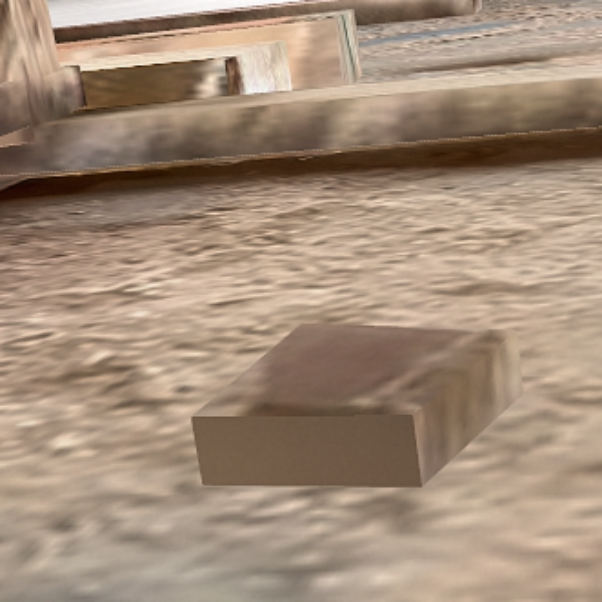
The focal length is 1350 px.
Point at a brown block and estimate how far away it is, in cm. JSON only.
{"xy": [351, 424], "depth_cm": 22.6}
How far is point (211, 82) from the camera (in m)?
0.66
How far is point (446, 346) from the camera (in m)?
0.26
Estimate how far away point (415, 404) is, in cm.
22.6
